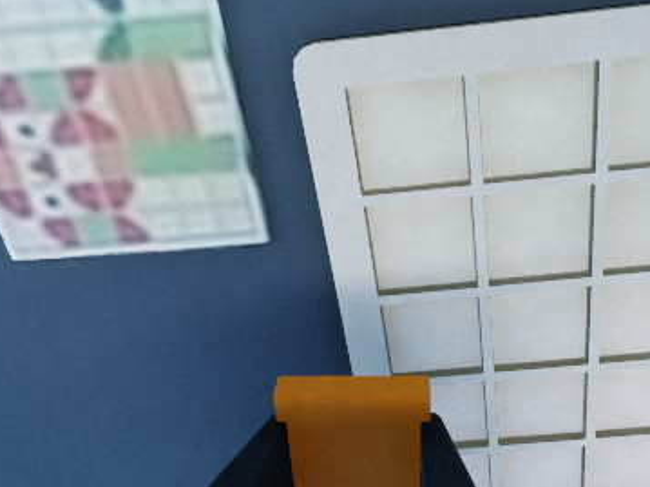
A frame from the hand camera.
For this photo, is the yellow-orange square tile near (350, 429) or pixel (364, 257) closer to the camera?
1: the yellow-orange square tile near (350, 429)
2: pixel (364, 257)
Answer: 1
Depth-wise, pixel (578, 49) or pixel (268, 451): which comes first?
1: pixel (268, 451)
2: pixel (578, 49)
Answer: 1
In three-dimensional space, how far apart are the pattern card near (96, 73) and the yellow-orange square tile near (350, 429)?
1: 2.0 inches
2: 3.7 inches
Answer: 2
